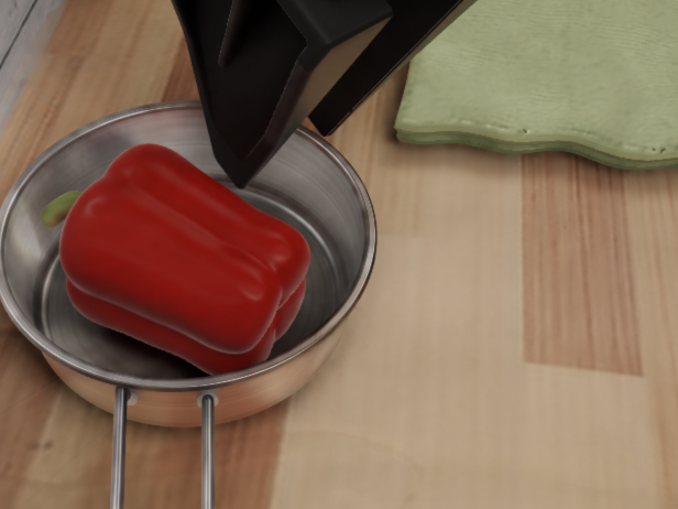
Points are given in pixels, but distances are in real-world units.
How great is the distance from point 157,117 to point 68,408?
8.9cm

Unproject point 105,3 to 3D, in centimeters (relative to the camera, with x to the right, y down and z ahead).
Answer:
(-8.9, -9.5, 33.3)

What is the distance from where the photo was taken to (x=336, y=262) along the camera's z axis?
254 mm

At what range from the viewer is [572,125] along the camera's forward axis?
0.284 metres

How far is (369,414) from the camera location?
22.4cm

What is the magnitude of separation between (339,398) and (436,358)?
1.14 inches

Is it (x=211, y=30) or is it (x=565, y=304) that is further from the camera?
(x=565, y=304)

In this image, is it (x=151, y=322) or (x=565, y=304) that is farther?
(x=565, y=304)

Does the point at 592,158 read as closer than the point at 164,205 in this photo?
No

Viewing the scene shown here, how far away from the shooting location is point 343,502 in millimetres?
207

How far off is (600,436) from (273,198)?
11.5 centimetres

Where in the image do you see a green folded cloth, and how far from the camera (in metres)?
[575,53], 0.306 metres

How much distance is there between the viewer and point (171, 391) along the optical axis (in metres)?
0.192

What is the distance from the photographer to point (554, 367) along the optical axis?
9.33 inches

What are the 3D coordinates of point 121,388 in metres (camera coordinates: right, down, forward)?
(-0.050, 0.030, 0.194)

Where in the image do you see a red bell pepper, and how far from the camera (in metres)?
(205, 262), 0.199 metres

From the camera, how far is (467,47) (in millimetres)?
307

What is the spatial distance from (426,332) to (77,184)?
0.108m

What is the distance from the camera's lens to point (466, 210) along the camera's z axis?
273 mm
